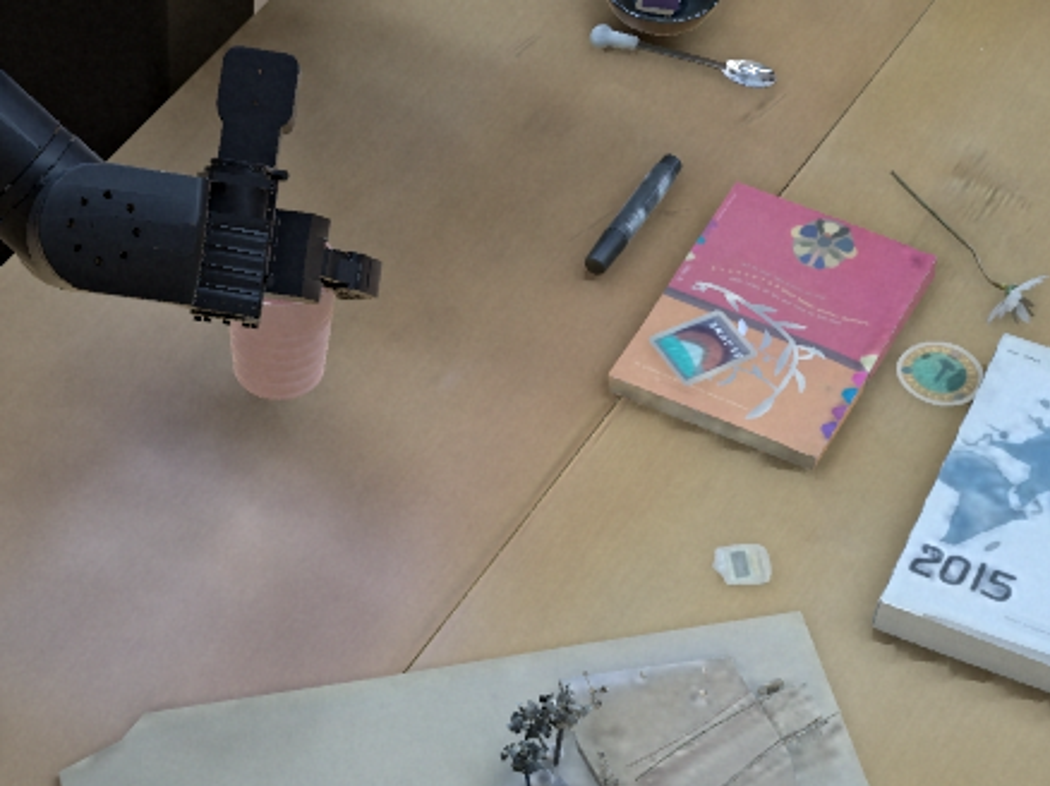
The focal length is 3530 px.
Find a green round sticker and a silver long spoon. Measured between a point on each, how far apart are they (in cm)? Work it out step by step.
Green round sticker: pixel (943, 365), depth ~ 257.8 cm
Silver long spoon: pixel (602, 34), depth ~ 277.8 cm
Offset in the image plane ~ 36.4 cm
Depth offset = 277.8 - 257.8 = 20.0 cm
Distance = sqrt(offset in the image plane**2 + depth offset**2) = sqrt(36.4**2 + 20.0**2) = 41.5 cm
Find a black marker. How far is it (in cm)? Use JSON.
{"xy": [641, 212], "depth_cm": 263.7}
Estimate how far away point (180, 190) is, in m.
2.077
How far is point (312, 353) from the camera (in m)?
2.421
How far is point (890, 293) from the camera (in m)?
2.600
